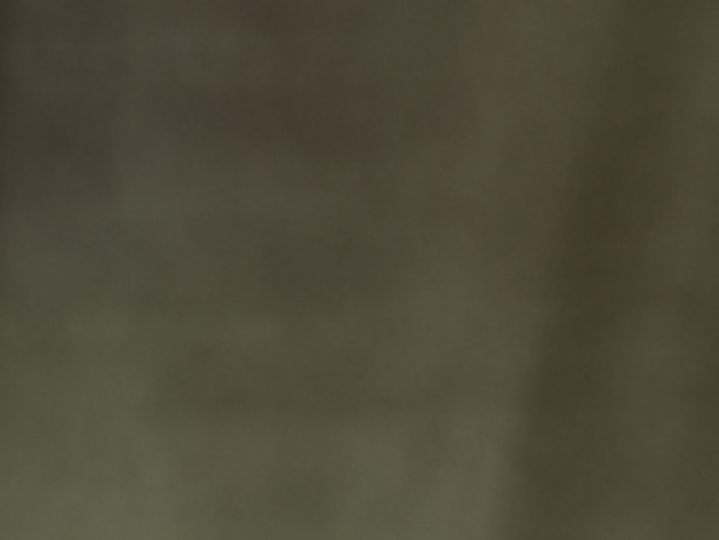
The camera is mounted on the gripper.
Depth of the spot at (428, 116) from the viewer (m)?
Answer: The spot at (428, 116) lies at roughly 0.142 m from the camera.
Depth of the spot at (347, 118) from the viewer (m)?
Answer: The spot at (347, 118) lies at roughly 0.142 m from the camera.
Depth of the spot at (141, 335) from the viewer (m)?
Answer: The spot at (141, 335) lies at roughly 0.149 m from the camera.
